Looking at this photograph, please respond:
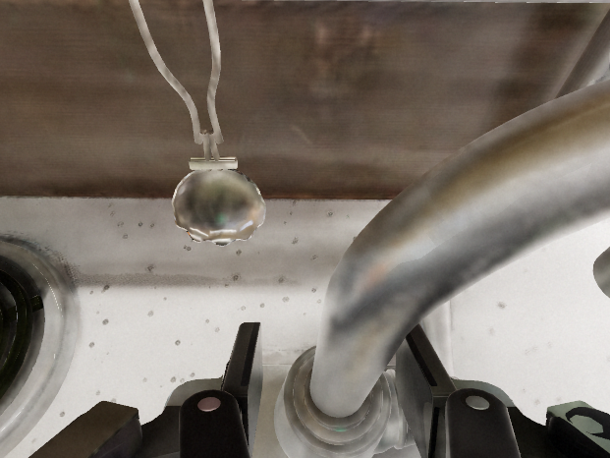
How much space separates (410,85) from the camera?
21.8 centimetres

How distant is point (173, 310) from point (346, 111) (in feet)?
0.465

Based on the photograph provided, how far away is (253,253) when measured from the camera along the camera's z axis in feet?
0.869

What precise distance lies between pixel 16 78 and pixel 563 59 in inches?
10.15

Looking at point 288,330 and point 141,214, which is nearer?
point 288,330

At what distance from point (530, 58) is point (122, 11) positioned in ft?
0.593

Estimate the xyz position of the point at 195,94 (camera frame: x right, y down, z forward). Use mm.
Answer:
(-55, -67, 223)

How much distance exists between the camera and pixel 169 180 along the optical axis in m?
0.281

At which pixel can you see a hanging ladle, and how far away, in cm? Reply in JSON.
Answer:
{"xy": [214, 194], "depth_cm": 19.0}

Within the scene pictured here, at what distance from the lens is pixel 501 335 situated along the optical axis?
240 mm

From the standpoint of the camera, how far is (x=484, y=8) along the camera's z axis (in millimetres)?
184

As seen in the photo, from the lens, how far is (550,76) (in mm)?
213

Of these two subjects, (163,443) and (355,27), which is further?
(355,27)

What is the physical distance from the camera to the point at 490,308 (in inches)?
9.77

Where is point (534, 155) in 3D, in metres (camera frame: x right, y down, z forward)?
(0.030, -0.009, 0.058)

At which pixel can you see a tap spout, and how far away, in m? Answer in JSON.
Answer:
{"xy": [535, 168], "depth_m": 0.057}

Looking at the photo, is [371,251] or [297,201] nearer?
[371,251]

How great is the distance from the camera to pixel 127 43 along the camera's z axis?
0.651 ft

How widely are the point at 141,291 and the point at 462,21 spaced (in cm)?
21.0
